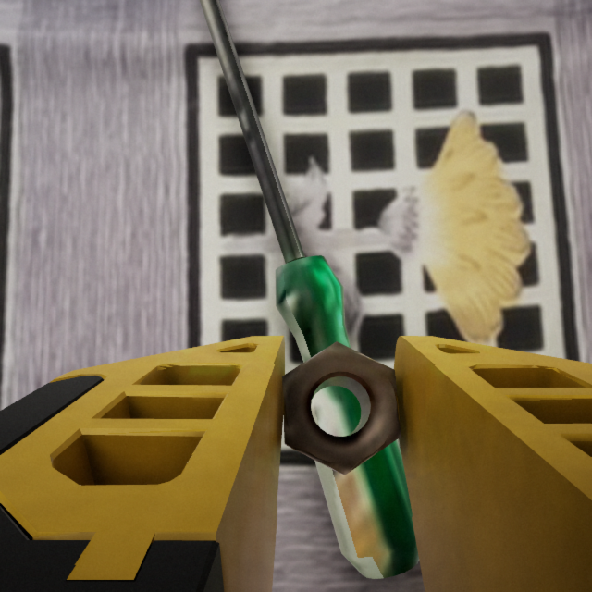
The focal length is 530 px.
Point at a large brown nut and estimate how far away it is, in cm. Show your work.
Pixel: (385, 430)
Opposite edges: (286, 444), (394, 370)
Span in the image = √((394 - 286)² + (444 - 370)²) = 131 px
Real span ≈ 2.1 cm
Distance = focal length · real span / span in the image = 530 · 2.1 / 131 = 8.5 cm
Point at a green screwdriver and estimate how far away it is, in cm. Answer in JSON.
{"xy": [318, 285], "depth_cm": 14.4}
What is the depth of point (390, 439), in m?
0.08
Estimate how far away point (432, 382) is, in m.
0.07
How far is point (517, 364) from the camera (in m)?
0.07
